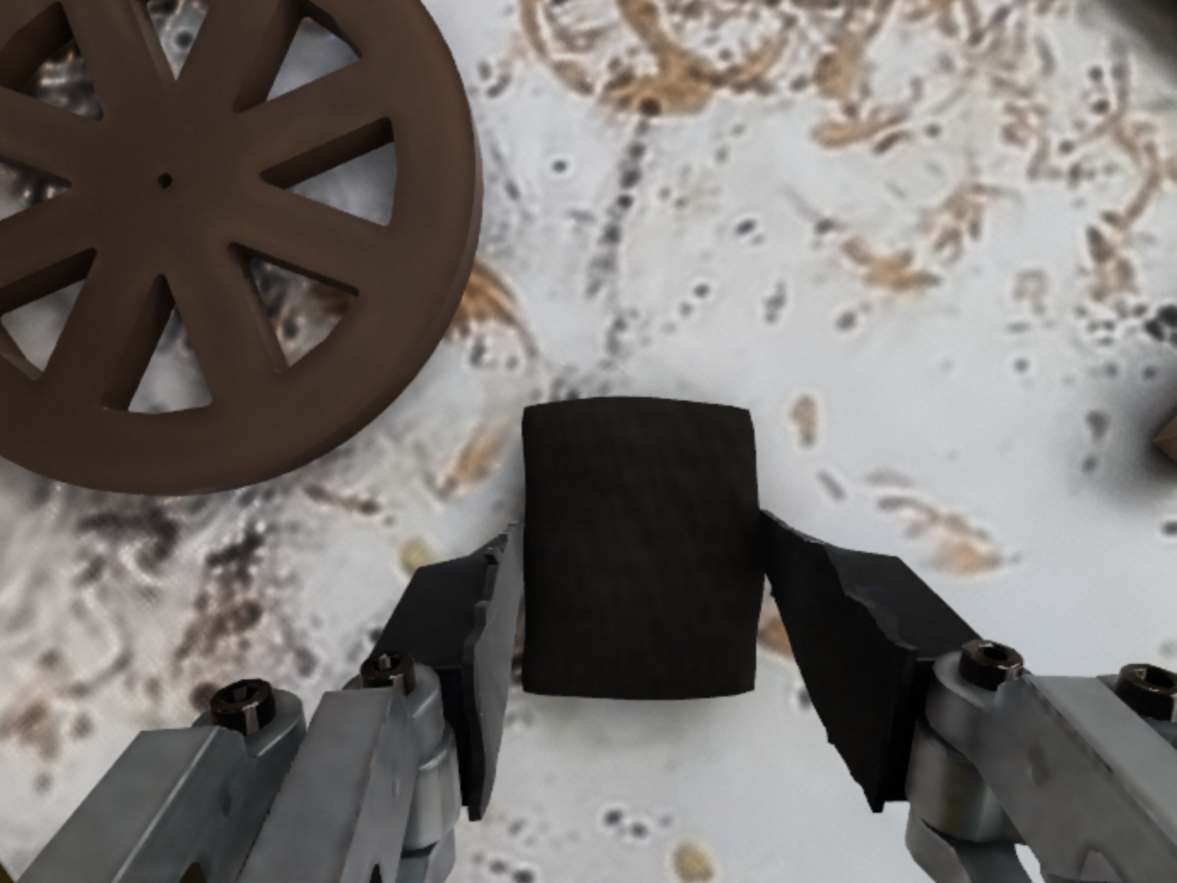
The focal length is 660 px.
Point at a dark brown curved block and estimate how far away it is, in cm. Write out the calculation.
Pixel: (681, 548)
Edge pixels: (643, 397), (643, 699)
Size in pixels = 699 - 397 = 302 px
Real size: about 5.7 cm
Distance = focal length * real size / size in pixels = 660 * 5.7 / 302 = 12.5 cm
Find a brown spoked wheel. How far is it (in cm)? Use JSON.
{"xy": [163, 242], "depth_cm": 13.6}
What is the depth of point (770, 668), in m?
0.131
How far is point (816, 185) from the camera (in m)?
0.141
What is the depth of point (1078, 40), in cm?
14.2
